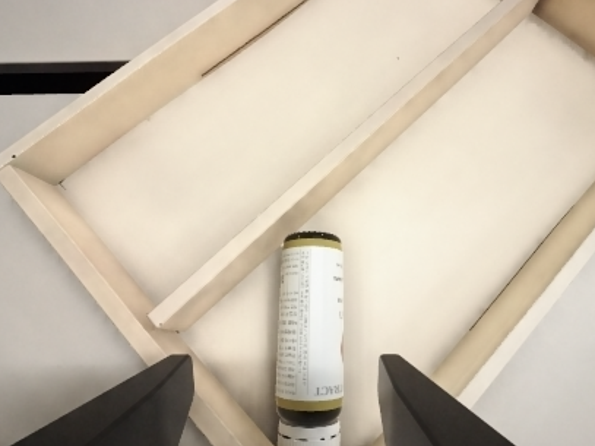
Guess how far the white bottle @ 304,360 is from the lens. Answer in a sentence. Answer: The white bottle @ 304,360 appears at a camera distance of 4.5 inches.
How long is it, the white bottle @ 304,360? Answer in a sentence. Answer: Tip to tip, the white bottle @ 304,360 measures about 2.5 inches.
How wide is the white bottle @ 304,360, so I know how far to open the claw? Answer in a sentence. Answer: To fit around the white bottle @ 304,360, the fingers should spread 0.9 inches.
